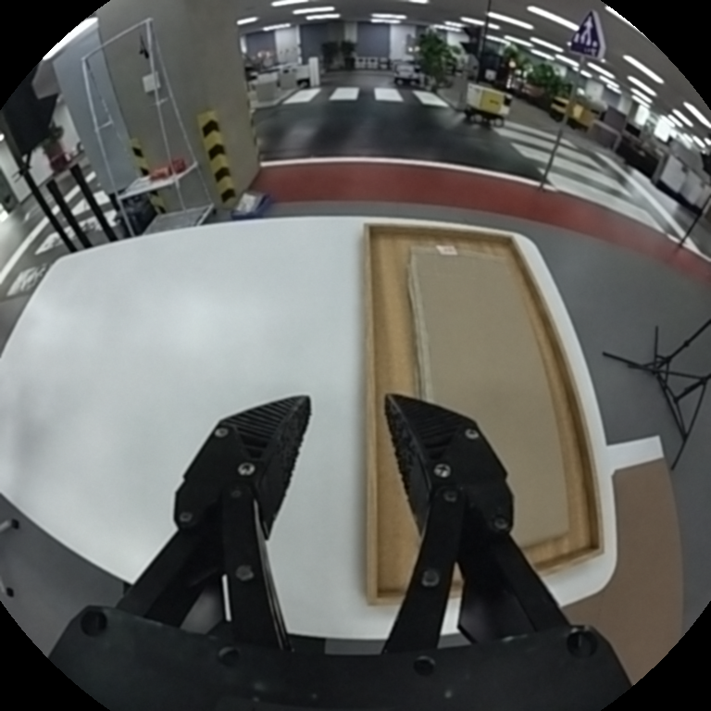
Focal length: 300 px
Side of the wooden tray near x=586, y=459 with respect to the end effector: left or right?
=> Right
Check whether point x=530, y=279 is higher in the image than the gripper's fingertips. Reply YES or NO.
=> YES
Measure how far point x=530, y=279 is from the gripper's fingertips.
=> About 38.2 cm
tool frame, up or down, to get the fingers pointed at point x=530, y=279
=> Up
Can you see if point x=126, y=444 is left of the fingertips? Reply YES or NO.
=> YES
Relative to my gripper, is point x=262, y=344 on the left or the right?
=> Left
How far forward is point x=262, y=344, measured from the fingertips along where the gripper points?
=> About 20.0 cm
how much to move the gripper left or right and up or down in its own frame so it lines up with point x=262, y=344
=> Left: 11.0 cm, down: 2.4 cm
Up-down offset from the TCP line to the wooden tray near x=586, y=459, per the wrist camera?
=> Down: 12.0 cm
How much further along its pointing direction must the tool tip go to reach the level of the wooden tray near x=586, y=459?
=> About 6.5 cm
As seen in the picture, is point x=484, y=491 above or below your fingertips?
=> Below
